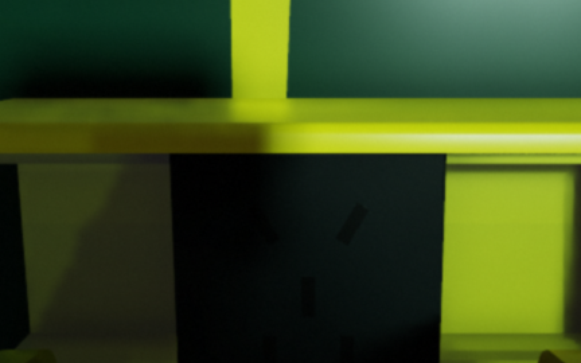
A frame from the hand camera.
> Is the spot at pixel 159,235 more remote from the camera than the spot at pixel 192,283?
yep
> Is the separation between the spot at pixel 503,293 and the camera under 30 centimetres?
yep
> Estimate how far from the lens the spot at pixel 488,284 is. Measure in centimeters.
The camera depth at the spot at pixel 488,284 is 16 centimetres.
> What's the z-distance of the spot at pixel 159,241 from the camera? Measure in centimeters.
The spot at pixel 159,241 appears at a camera distance of 16 centimetres.
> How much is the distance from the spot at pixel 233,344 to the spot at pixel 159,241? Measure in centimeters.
The spot at pixel 159,241 lies at a distance from the spot at pixel 233,344 of about 5 centimetres.
